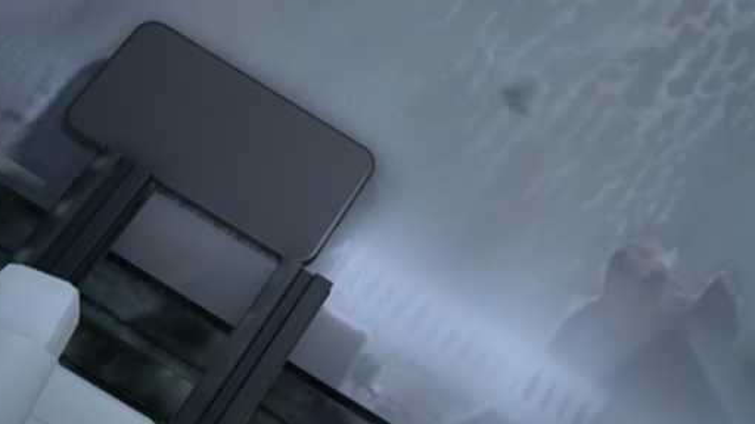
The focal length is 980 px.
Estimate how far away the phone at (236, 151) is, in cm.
54.8
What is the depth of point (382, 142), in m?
0.584
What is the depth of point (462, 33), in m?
0.623
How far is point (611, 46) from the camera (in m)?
0.647
